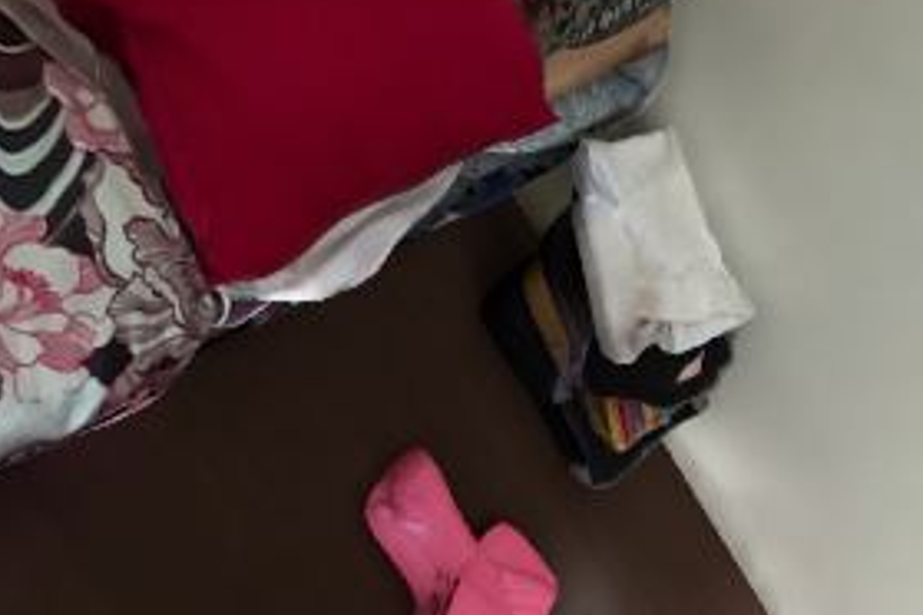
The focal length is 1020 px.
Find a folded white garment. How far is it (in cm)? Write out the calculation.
Pixel: (673, 269)
Endpoints: (635, 136), (681, 351)
Span in the image = sqrt((681 - 635)**2 + (351 - 136)**2) = 220 px
Real span ~ 18.9 cm
Depth = focal length * real span / span in the image = 1020 * 18.9 / 220 = 87.6 cm
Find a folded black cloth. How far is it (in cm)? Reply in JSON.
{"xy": [564, 418], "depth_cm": 95.0}
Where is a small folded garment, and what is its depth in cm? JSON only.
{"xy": [610, 418], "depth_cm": 92.3}
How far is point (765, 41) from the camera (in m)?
0.824
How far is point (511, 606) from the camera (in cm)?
89.0
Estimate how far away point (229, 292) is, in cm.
59.5
